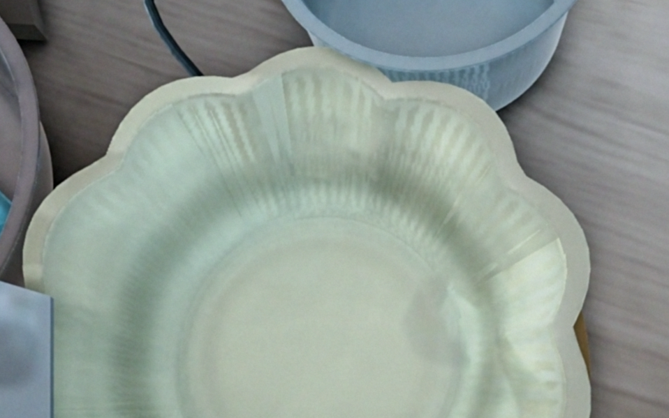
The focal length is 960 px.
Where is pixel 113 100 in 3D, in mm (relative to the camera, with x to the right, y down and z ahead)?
(-54, -27, 237)

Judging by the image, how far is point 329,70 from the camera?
0.621 feet

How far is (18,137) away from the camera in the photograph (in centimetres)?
23.4

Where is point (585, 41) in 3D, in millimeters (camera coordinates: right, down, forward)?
(59, -40, 226)

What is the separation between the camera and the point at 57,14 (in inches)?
9.74

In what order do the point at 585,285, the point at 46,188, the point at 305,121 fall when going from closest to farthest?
1. the point at 585,285
2. the point at 305,121
3. the point at 46,188

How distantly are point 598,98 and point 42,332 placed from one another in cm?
13.1

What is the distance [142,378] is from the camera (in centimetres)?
19.8

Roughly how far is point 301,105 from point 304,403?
0.062 metres

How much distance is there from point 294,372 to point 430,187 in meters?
0.049

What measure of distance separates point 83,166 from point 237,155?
5.0 centimetres

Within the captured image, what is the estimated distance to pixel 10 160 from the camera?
0.763 ft

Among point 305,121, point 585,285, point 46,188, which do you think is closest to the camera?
point 585,285

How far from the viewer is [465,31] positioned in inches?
8.99

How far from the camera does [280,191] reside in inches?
8.22

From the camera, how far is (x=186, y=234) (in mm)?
205

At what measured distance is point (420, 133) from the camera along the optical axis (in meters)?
0.190

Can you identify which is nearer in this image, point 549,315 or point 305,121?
point 549,315

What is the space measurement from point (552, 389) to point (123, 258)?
0.089 meters

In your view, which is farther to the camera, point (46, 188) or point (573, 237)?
point (46, 188)

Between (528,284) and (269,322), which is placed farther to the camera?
(269,322)

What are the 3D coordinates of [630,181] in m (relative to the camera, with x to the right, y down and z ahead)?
(0.066, -0.006, 0.213)

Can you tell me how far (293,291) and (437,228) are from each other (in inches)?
1.37
